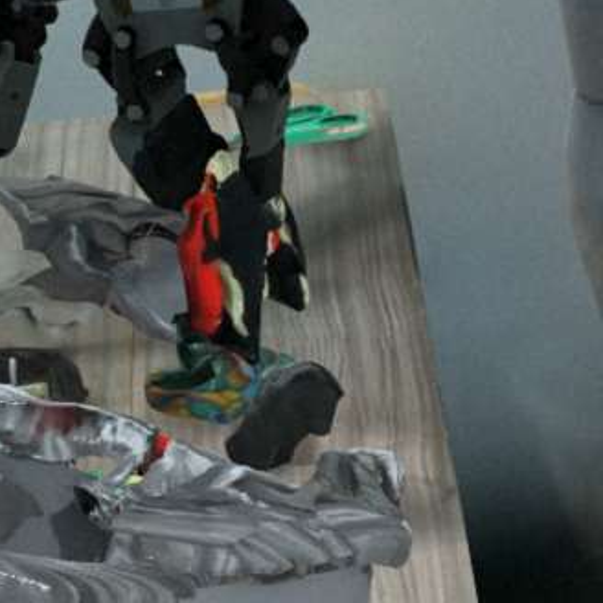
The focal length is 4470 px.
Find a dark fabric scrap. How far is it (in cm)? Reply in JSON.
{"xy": [273, 438], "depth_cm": 202.8}
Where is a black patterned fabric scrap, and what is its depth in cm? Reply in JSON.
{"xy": [234, 278], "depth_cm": 190.8}
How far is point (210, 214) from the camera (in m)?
1.914
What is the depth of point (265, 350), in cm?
212.9
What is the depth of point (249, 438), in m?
2.029
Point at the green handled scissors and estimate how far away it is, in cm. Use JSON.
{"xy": [296, 131], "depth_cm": 256.5}
